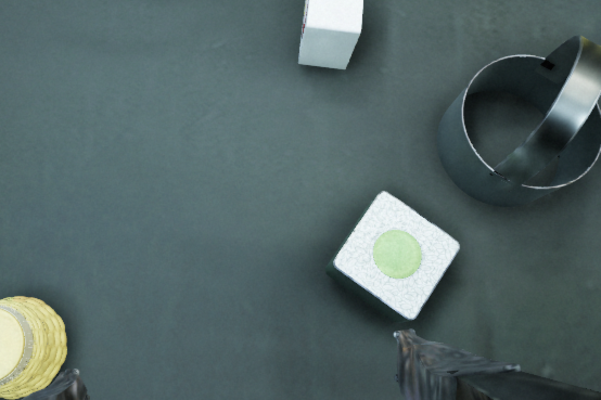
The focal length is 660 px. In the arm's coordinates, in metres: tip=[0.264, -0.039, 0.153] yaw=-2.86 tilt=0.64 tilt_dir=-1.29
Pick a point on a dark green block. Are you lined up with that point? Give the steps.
Dark green block: pixel (407, 248)
Going straight down, the gripper lands at: (237, 358)
Offset right in the picture: about 0.069 m
Offset up in the picture: about 0.035 m
Picture right, in the arm's axes = (cos(yaw), sin(yaw)) = (cos(-2.86), sin(-2.86)) = (-0.961, -0.278)
Picture up, in the arm's axes = (-sin(yaw), cos(yaw)) = (0.278, -0.961)
Move = offset right * picture right + offset up * picture up = 0.069 * (-0.961, -0.278) + 0.035 * (0.278, -0.961) = (-0.057, -0.053) m
New position = tip + move = (0.264, -0.039) + (-0.057, -0.053) = (0.207, -0.092) m
Distance to move = sqrt((-0.057)^2 + (-0.053)^2) = 0.078 m
Lined up (within 0.02 m)? 0.078 >= 0.02, so no
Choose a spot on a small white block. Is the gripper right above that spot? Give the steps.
Small white block: pixel (335, 15)
Going straight down, the gripper lands at: (237, 358)
Offset right in the picture: about 0.049 m
Offset up in the picture: about 0.127 m
Picture right, in the arm's axes = (cos(yaw), sin(yaw)) = (cos(-2.86), sin(-2.86)) = (-0.961, -0.278)
Picture up, in the arm's axes = (-sin(yaw), cos(yaw)) = (0.278, -0.961)
Move = offset right * picture right + offset up * picture up = 0.049 * (-0.961, -0.278) + 0.127 * (0.278, -0.961) = (-0.012, -0.136) m
New position = tip + move = (0.264, -0.039) + (-0.012, -0.136) = (0.252, -0.175) m
Distance to move = sqrt((-0.012)^2 + (-0.136)^2) = 0.137 m
Lined up (within 0.02 m)? 0.137 >= 0.02, so no
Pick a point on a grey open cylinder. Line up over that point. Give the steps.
Grey open cylinder: pixel (546, 88)
Going straight down, the gripper lands at: (237, 358)
Offset right in the picture: about 0.139 m
Offset up in the picture: about 0.099 m
Picture right, in the arm's axes = (cos(yaw), sin(yaw)) = (cos(-2.86), sin(-2.86)) = (-0.961, -0.278)
Picture up, in the arm's axes = (-sin(yaw), cos(yaw)) = (0.278, -0.961)
Move = offset right * picture right + offset up * picture up = 0.139 * (-0.961, -0.278) + 0.099 * (0.278, -0.961) = (-0.106, -0.134) m
New position = tip + move = (0.264, -0.039) + (-0.106, -0.134) = (0.158, -0.173) m
Distance to move = sqrt((-0.106)^2 + (-0.134)^2) = 0.171 m
Lined up already (within 0.02 m)? 0.171 >= 0.02, so no
